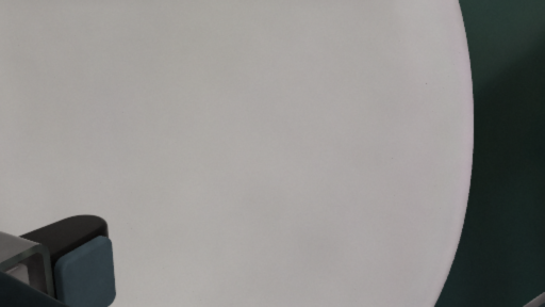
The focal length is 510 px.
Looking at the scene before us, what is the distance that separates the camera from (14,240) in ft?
0.412

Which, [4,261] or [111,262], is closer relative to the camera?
[4,261]

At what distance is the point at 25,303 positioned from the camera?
16 millimetres

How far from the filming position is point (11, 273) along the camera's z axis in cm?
11.9

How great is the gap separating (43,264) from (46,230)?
0.058 ft

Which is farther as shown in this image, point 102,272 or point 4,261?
point 102,272

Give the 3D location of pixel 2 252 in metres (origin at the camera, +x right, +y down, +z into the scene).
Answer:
(-0.063, 0.023, 0.120)

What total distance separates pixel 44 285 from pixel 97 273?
0.049ft

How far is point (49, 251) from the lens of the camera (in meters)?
0.132

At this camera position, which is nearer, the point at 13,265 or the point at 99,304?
the point at 13,265

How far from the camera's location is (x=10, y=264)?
0.118 meters

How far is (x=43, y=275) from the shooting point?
0.421ft

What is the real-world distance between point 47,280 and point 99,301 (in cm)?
1.9

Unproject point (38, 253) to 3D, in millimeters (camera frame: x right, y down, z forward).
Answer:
(-57, 24, 126)

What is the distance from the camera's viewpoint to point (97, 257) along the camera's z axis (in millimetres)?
140

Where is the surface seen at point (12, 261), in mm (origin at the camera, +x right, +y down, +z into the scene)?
(-60, 25, 118)

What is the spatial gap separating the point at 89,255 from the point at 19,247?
0.019m

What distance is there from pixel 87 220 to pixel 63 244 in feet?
0.049

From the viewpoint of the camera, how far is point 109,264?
145mm

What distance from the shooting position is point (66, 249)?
13.4cm
